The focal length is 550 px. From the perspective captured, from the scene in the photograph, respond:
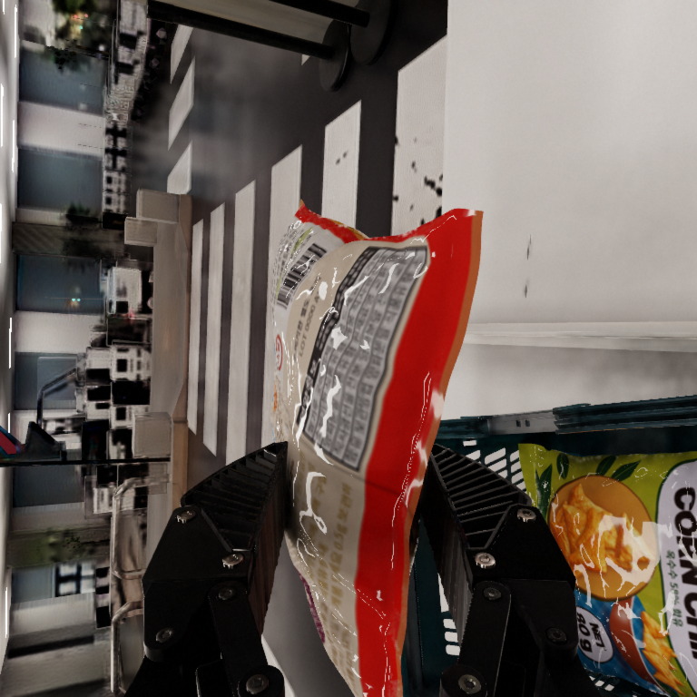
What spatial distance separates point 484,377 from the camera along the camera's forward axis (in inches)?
22.37

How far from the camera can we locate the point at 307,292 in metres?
0.18

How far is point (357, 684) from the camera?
0.568 feet

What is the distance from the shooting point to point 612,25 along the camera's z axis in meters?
0.44

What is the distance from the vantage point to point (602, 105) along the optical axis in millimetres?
444

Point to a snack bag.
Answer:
[371,439]

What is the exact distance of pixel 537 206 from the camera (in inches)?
19.89

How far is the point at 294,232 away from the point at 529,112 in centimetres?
36.7

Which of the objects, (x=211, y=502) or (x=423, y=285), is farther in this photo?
(x=211, y=502)

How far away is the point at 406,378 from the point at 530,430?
0.18 meters

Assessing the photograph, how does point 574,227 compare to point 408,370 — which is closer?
point 408,370

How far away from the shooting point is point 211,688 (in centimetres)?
10.4

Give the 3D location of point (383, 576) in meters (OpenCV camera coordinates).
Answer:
(0.010, 0.063, 0.153)

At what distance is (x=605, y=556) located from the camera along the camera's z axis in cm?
36.4

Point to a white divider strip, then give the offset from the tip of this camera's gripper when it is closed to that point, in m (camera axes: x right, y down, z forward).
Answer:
(675,342), offset (0.224, -0.049, 0.183)

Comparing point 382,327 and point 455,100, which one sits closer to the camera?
point 382,327

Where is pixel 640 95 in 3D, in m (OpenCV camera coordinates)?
(0.218, -0.189, 0.414)

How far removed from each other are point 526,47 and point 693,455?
1.297ft
